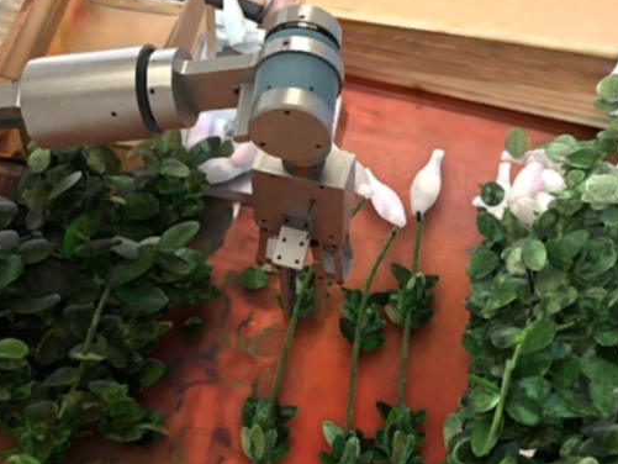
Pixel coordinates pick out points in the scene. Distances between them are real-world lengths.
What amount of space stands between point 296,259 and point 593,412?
0.298 m

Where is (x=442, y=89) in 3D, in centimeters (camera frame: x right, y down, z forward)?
(16.3, -17.4, 144.1)

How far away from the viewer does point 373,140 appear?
142.6 centimetres

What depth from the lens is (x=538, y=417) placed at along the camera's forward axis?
1069 millimetres

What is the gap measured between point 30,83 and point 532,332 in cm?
52.5

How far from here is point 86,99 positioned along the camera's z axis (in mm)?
859

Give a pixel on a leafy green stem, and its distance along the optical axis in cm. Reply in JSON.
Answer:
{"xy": [265, 425], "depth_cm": 118.7}

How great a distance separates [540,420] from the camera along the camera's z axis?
106.8 cm

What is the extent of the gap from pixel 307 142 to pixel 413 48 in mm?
644

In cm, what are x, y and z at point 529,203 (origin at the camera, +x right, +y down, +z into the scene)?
(23.6, -3.1, 126.7)

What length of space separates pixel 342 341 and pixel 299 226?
276 millimetres

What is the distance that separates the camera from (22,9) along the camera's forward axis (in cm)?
152.0

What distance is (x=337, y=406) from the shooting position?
4.032ft

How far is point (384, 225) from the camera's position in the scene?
4.453ft

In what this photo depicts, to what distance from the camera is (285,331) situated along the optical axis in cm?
127.5
